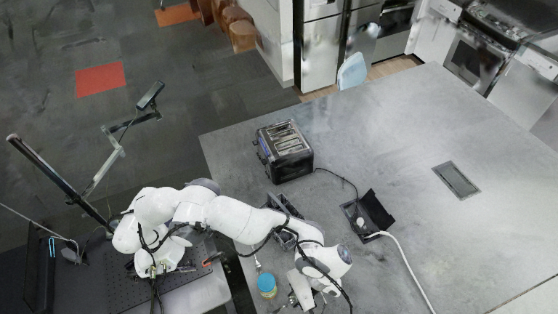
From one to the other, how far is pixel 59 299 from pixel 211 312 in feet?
3.504

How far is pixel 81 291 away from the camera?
1.358m

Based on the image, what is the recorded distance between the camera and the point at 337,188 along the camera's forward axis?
162.5 cm

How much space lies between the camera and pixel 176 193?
0.947 meters

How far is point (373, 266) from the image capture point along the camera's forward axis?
136.5 centimetres

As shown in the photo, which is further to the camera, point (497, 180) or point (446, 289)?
point (497, 180)

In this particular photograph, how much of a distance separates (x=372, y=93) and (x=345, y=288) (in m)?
1.301

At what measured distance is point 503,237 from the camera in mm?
1416

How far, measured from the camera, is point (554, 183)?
157.6 cm

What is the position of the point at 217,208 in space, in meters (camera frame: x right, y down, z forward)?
(-0.172, 0.144, 0.858)

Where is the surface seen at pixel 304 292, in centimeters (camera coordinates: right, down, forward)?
(8.3, 44.7, 101.0)

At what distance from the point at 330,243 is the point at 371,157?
1.909ft

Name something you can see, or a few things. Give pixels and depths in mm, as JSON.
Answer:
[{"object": "robot table", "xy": [97, 281], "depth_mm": 1382}, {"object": "white cable", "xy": [382, 232], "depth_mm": 1427}, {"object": "blue jar lid", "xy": [269, 283], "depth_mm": 1217}]

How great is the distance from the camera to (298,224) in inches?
40.46

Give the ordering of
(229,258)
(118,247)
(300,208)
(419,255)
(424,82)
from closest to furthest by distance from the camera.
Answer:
(118,247) < (419,255) < (300,208) < (424,82) < (229,258)

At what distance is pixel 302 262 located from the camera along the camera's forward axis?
0.950 meters

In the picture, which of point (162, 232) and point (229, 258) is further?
point (229, 258)

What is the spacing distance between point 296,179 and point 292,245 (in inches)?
15.53
